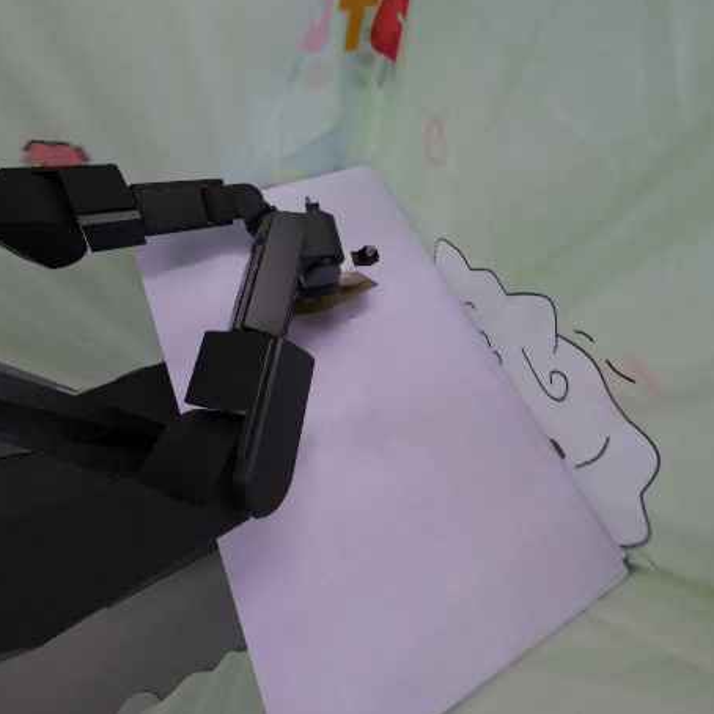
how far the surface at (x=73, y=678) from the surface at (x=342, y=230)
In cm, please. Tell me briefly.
The surface at (x=73, y=678) and the surface at (x=342, y=230) sit about 151.4 centimeters from each other.

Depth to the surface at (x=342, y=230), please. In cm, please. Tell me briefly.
The distance from the camera to the surface at (x=342, y=230) is 73.8 centimeters.

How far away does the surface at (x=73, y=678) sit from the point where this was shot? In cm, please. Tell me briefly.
The surface at (x=73, y=678) lies at roughly 97.4 centimeters from the camera.

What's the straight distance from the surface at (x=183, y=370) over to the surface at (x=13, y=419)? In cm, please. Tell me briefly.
The distance from the surface at (x=183, y=370) to the surface at (x=13, y=419) is 23.6 centimeters.

